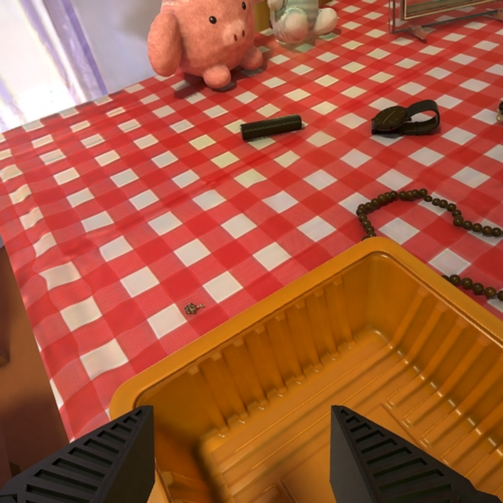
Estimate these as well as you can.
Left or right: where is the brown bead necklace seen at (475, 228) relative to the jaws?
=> right
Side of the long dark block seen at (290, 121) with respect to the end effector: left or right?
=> right
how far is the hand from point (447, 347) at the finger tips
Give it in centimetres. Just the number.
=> 15.4
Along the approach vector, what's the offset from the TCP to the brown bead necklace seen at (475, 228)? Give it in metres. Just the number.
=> 0.204
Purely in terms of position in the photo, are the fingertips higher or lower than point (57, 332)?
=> lower
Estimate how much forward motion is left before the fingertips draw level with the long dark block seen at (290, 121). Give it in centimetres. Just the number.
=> 35.3
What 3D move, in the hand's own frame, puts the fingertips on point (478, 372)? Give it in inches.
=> right 5.2, down 0.5 and forward 3.4
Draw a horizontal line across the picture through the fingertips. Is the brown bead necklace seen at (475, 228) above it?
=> yes
